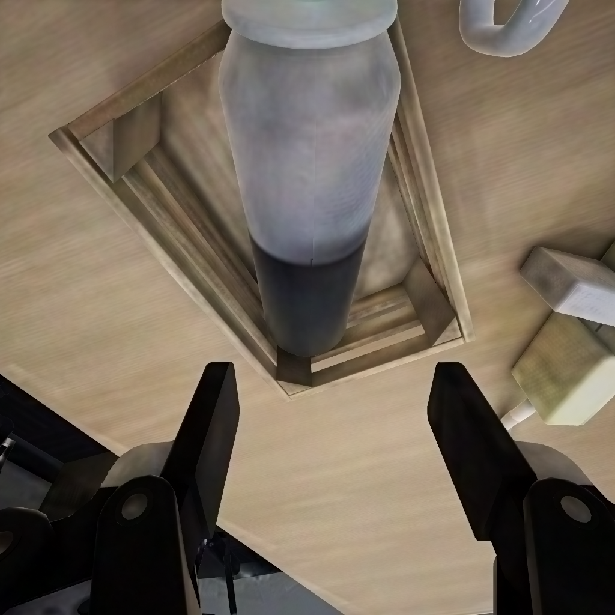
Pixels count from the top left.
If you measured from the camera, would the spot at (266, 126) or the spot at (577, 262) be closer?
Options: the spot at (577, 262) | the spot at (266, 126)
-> the spot at (266, 126)
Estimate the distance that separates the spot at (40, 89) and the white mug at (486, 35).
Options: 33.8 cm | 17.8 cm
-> 17.8 cm
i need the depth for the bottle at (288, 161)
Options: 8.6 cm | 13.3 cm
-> 8.6 cm
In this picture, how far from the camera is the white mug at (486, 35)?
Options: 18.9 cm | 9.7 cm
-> 9.7 cm
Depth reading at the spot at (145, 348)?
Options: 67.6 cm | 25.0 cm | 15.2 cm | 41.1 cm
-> 25.0 cm
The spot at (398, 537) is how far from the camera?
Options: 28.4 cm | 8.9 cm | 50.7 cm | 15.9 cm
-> 50.7 cm
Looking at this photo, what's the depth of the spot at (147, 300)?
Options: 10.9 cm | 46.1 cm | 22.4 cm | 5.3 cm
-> 22.4 cm
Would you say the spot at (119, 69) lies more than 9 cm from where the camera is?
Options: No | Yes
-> Yes
